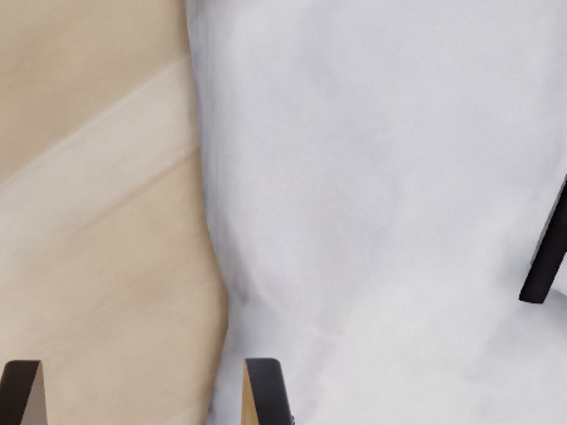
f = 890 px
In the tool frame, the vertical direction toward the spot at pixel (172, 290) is down.
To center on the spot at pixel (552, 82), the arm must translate right.
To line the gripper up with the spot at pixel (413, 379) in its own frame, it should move 3.6 inches right and 2.0 inches down.
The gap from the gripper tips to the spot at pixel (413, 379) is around 5.4 inches.
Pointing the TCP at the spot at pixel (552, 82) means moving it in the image up.
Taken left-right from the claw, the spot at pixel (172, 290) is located 0.3 inches right.
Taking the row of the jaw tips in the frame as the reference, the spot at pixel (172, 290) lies above it.
